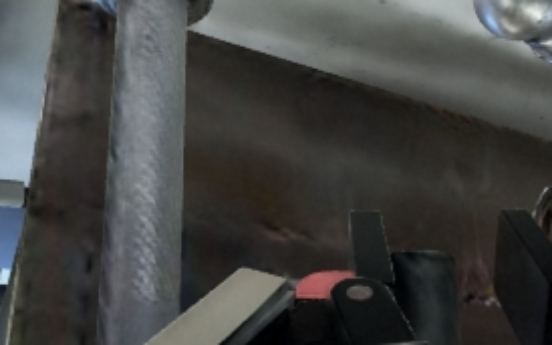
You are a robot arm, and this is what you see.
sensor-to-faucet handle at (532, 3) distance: 7 inches
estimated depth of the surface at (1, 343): 30 inches
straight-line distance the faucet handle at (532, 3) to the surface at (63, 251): 7 inches
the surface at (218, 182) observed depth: 11 inches
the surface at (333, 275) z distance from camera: 5 inches
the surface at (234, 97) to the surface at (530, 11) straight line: 6 inches
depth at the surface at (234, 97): 12 inches
